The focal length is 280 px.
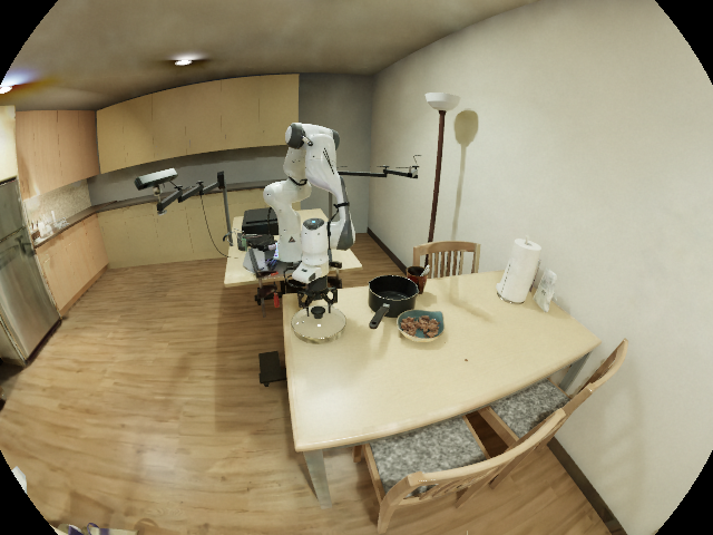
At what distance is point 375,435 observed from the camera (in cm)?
62.5

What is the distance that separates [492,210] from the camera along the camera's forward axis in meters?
1.619

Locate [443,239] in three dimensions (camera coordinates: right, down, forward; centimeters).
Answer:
(74.0, -24.0, 224.8)

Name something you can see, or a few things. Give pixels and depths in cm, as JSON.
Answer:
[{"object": "chair", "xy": [398, 486], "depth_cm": 49.0}, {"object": "black pot", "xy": [389, 295], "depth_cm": 123.0}, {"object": "white bag", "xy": [549, 276], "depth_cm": 107.1}, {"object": "glass lid", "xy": [322, 326], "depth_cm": 95.5}, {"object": "white paper towel roll", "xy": [519, 250], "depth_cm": 109.2}, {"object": "blue bowl", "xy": [410, 313], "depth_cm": 107.5}]

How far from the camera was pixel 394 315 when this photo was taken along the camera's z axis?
1.071 metres

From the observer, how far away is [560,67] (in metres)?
0.848

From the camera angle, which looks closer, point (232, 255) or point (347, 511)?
point (347, 511)

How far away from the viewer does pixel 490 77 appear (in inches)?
53.10

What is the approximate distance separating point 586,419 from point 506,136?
1662 mm

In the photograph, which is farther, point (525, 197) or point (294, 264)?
point (525, 197)

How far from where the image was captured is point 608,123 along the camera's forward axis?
71.7cm

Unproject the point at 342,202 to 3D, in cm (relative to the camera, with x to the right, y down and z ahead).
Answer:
(-4.7, -22.0, 91.5)

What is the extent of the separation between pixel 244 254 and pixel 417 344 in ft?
3.522

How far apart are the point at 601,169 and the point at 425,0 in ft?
4.638

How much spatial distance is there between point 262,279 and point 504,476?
4.900 feet

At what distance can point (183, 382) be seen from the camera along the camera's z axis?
153.9cm

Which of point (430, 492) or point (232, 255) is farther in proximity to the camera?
point (232, 255)

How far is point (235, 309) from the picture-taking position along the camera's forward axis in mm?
2378
